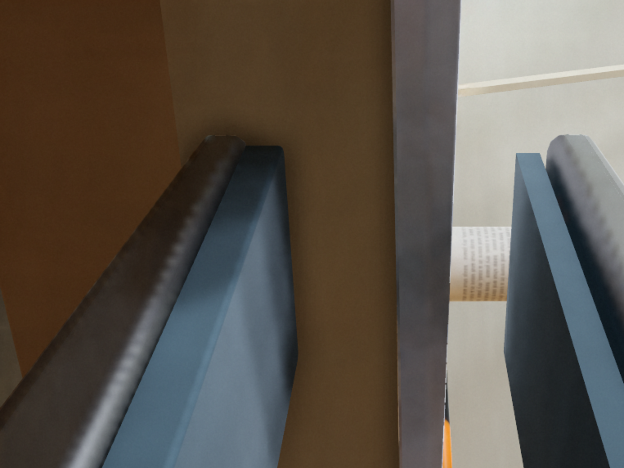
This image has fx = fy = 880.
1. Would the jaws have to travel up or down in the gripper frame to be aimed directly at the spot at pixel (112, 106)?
Down.
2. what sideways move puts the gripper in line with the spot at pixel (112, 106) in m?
Left 0.066 m.
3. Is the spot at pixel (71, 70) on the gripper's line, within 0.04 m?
Nope.
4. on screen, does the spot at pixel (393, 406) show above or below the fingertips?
Below.
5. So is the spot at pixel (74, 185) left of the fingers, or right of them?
Left.
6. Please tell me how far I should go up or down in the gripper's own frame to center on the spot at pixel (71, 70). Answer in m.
Down 0.019 m.
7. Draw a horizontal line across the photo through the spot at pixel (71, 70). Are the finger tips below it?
Yep.
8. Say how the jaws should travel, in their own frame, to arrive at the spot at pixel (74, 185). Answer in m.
Left 0.078 m; down 0.046 m; forward 0.122 m.
